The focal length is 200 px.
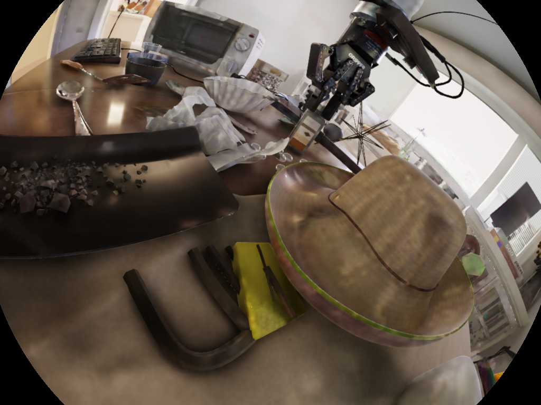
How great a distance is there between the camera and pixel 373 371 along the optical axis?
0.12m

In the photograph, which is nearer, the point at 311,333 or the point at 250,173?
the point at 311,333

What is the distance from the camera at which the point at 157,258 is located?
0.342 feet

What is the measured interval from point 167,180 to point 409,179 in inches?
7.74

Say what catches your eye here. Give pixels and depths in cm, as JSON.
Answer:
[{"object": "white toaster oven", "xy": [201, 33], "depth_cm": 40.6}, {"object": "wide-brimmed hat", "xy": [394, 279], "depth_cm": 13.4}, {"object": "slotted spatula", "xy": [121, 81], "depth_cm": 21.7}, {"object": "black curved pan", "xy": [47, 203], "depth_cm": 6.8}, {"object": "white crumpled sheet", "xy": [222, 135], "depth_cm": 21.2}, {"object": "metal spoon", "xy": [76, 93], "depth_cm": 15.4}]

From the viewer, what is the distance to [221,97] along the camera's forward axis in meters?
0.32

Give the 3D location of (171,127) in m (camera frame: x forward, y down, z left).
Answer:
(0.173, -0.075, 0.099)

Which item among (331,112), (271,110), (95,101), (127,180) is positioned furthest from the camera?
(271,110)

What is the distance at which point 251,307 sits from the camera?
4.24 inches

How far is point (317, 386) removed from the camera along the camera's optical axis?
0.09 m

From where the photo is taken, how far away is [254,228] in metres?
0.18

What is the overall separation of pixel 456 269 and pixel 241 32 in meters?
0.71

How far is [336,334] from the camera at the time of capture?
13.4 centimetres

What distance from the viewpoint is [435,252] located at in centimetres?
12.4

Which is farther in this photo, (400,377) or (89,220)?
(400,377)

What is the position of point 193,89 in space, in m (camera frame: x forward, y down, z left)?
(0.254, -0.171, 0.117)

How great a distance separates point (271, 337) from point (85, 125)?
10.25 inches

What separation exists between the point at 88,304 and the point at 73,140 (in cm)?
13.0
